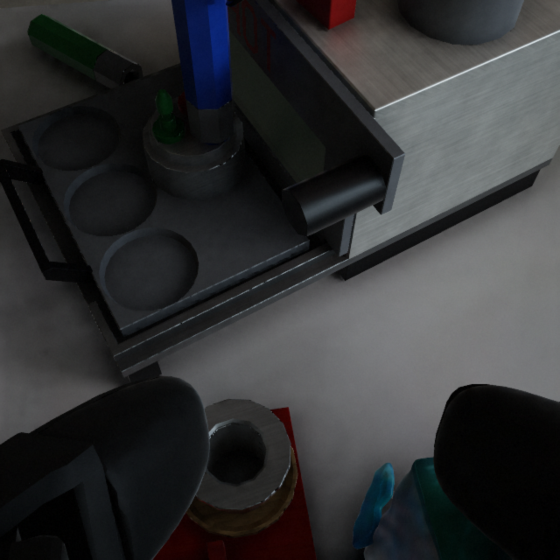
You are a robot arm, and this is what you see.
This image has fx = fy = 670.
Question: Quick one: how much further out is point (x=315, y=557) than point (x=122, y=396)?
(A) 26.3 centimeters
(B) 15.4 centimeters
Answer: (B)

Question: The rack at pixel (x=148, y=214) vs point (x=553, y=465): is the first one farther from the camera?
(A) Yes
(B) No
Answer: (A)

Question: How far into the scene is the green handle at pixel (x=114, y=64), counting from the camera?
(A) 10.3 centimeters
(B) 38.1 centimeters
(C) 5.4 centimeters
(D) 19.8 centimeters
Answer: (B)

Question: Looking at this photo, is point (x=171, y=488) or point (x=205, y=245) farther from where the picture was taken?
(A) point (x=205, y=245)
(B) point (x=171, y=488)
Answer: (A)

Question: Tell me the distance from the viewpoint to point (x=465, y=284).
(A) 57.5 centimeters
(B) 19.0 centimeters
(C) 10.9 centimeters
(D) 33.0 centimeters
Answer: (D)

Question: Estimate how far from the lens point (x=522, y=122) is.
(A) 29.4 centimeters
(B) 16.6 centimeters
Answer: (A)

